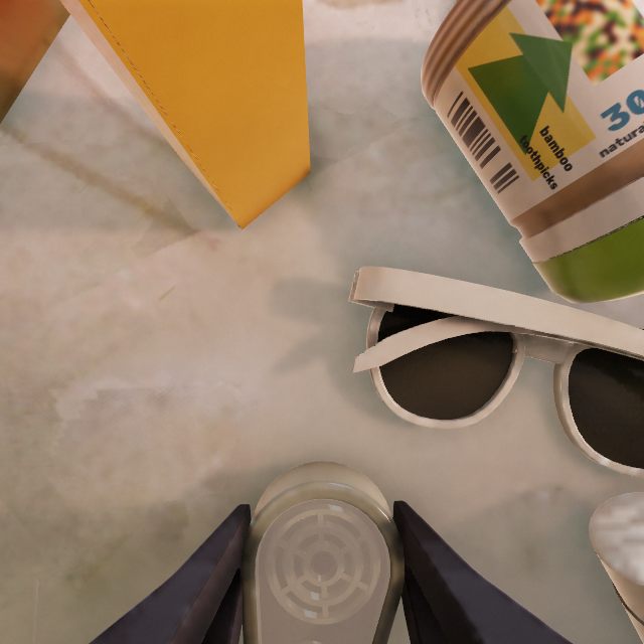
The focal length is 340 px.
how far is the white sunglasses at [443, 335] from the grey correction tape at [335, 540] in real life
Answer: About 5.8 centimetres
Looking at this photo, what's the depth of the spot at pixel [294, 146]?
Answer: About 8.7 centimetres
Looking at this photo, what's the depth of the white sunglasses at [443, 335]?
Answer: About 8.8 centimetres
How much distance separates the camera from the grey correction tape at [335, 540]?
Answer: About 8.6 centimetres
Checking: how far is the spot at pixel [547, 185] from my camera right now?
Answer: About 7.7 centimetres
